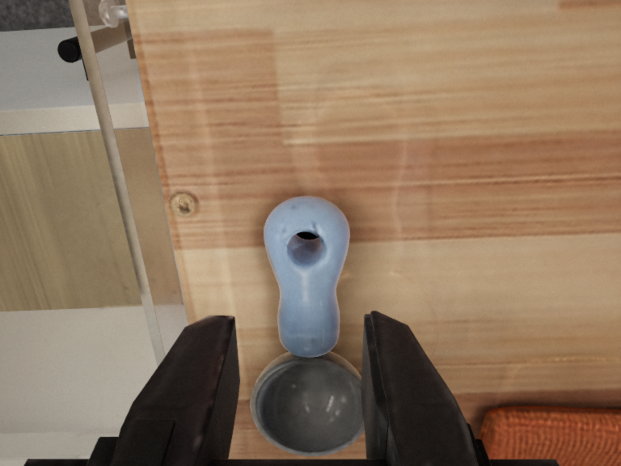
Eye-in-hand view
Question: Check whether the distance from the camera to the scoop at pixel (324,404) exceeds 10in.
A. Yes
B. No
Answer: B. No

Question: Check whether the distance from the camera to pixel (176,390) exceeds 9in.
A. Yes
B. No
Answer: B. No

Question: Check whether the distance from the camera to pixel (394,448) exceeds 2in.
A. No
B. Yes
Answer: B. Yes

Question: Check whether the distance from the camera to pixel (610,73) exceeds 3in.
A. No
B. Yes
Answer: B. Yes

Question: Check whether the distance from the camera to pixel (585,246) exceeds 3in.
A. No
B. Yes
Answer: B. Yes

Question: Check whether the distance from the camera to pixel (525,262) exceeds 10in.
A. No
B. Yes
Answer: A. No

